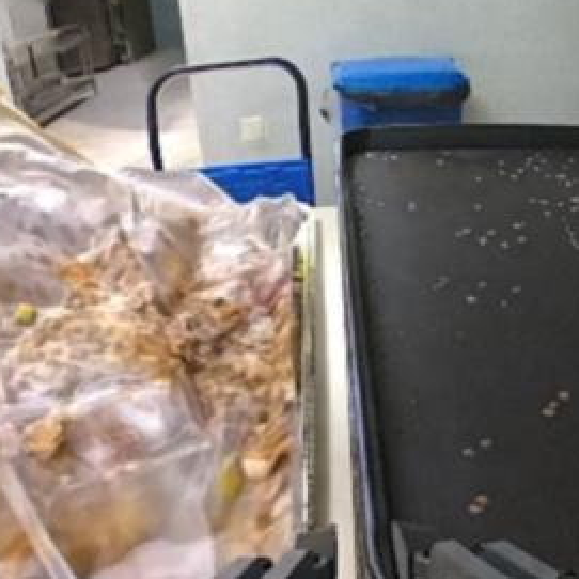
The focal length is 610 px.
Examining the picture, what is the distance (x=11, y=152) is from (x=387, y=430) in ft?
1.621

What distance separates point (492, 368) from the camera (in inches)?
13.32

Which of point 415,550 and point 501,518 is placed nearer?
point 415,550

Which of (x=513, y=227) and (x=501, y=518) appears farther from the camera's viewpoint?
(x=513, y=227)

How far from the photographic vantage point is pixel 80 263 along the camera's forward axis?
54.2 centimetres

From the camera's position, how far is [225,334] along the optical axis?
518 millimetres

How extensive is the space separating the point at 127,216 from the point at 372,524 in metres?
0.466

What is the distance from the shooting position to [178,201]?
0.668 metres

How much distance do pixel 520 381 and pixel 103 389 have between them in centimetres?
27.1

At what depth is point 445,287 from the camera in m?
0.419

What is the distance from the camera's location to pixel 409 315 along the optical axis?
39.4 centimetres

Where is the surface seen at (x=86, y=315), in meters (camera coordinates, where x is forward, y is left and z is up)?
(0.470, 0.162, -0.019)

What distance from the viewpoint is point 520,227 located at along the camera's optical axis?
49.0 cm

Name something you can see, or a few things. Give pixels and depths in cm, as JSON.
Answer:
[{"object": "blue flatbed trolley", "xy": [244, 180], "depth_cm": 165.7}]

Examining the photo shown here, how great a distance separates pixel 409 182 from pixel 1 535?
475mm

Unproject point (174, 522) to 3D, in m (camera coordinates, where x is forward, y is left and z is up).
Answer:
(0.347, 0.071, -0.140)

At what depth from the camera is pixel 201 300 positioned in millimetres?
566

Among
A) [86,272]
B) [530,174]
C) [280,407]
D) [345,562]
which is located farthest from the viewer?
[530,174]
